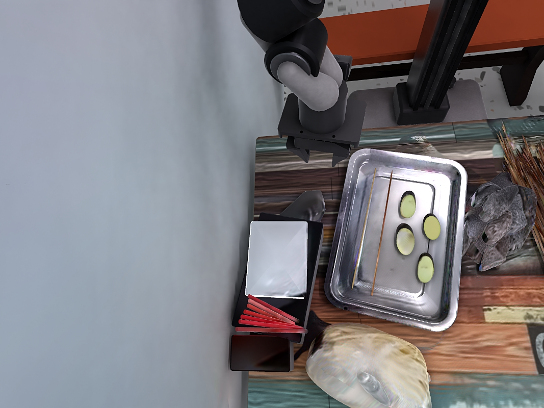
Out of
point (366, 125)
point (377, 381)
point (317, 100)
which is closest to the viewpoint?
point (317, 100)

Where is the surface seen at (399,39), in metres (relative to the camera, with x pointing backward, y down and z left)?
(-1.202, -0.534, -0.416)

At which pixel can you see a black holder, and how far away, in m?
(265, 353), 0.557 m

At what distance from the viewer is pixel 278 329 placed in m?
0.513

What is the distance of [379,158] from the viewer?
0.714 metres

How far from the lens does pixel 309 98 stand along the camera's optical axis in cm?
38.8

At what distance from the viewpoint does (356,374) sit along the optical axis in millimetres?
519

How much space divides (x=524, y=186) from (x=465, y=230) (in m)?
0.126

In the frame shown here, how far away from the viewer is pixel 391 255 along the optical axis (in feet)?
2.125

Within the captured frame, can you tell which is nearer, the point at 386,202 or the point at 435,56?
the point at 386,202

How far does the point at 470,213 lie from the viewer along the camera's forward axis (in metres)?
0.646

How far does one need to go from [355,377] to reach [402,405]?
0.075 metres

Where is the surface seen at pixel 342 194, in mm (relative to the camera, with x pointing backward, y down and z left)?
(-688, -18, -133)

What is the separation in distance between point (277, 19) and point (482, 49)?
3.692 ft

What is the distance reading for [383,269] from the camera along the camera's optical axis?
640 millimetres

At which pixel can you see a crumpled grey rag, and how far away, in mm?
(501, 212), 618 mm

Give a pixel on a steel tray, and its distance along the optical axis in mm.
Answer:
[432, 306], 609 mm

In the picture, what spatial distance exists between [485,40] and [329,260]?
3.183 ft

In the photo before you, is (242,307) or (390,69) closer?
(242,307)

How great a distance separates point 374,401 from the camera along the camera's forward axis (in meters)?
0.520
